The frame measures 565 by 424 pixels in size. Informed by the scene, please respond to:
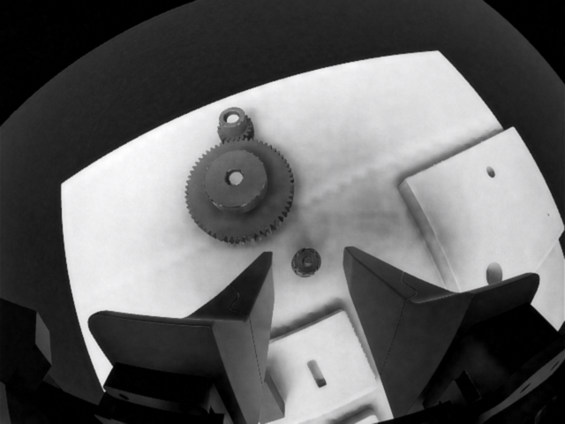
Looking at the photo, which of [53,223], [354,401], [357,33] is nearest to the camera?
[354,401]

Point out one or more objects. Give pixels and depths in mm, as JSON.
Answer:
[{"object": "large grey gear", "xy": [210, 213], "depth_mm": 133}, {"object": "small grey gear", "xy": [237, 127], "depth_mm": 139}]

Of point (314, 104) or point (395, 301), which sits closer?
point (395, 301)

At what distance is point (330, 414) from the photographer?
0.107m

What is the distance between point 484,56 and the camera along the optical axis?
0.695 ft

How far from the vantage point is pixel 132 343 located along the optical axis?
3.7cm

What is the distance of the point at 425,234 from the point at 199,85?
203 millimetres

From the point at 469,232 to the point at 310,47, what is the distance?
0.660 ft

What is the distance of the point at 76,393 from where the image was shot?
0.110 meters

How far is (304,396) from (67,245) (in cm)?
18.7

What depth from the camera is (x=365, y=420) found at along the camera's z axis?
0.324 ft

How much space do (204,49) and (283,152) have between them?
5.95 inches

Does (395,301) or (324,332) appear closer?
(395,301)

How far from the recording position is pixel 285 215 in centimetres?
14.0

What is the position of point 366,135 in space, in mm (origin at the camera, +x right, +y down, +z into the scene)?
(57, -51, 158)

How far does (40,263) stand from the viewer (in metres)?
0.140

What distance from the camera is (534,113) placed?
0.608 ft

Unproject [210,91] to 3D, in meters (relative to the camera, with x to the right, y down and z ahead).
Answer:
(-0.058, -0.097, 0.182)
